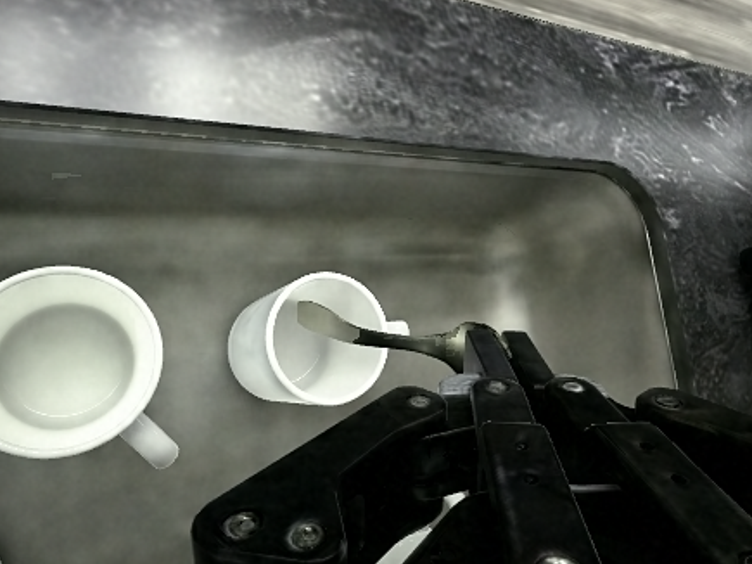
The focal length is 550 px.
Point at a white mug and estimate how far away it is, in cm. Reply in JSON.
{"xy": [57, 346], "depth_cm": 29.4}
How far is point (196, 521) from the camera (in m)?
0.080
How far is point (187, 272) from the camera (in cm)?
33.8
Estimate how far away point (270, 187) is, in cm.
28.8
